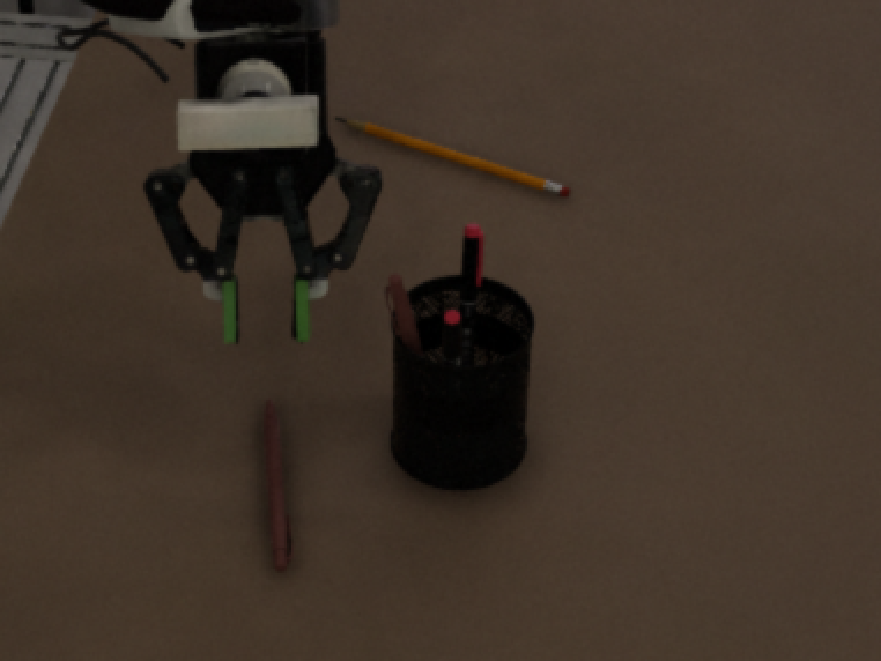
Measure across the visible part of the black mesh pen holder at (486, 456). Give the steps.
True span ~ 7.9 cm
Edge pixels: (393, 382), (528, 382)
Span in the image = 528 - 393 = 135 px
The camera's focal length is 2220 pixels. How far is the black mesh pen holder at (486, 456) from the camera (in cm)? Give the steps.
Distance from the camera = focal length * true span / span in the image = 2220 * 7.9 / 135 = 129.9 cm
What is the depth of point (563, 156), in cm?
155.1
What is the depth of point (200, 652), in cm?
125.2
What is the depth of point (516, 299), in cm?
130.3
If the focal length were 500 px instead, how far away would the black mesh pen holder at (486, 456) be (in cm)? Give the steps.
Distance from the camera = focal length * true span / span in the image = 500 * 7.9 / 135 = 29.3 cm
